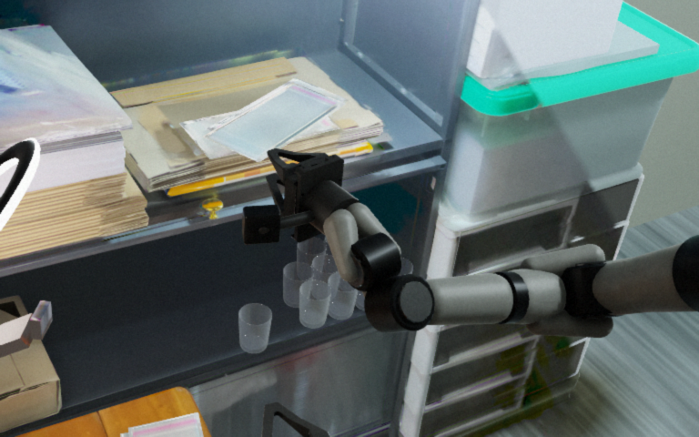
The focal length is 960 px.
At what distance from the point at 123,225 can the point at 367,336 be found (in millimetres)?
570

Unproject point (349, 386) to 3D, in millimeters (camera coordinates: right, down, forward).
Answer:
(-1, 293, 1673)

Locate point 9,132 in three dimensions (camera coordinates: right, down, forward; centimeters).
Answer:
(-37.1, -9.4, 104.7)

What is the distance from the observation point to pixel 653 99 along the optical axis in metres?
1.605

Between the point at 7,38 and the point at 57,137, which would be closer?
the point at 57,137

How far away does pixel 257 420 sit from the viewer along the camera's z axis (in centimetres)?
158.8

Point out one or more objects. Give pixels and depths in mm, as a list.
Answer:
- glass (259,332): 1452 mm
- flat cartons (55,230): 1134 mm
- packet (242,131): 1279 mm

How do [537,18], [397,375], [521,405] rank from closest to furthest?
[537,18], [397,375], [521,405]

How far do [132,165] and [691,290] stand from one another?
2.334ft

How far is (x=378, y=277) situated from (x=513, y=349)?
2.598 ft

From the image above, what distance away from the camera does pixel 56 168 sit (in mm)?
1092

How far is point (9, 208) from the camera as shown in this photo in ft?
2.675

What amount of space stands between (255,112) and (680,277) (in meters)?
0.607

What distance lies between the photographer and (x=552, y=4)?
1.355 metres

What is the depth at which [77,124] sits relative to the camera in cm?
107.5

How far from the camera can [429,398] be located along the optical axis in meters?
1.756

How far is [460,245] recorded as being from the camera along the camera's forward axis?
5.079 ft

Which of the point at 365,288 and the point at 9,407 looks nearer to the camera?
the point at 365,288
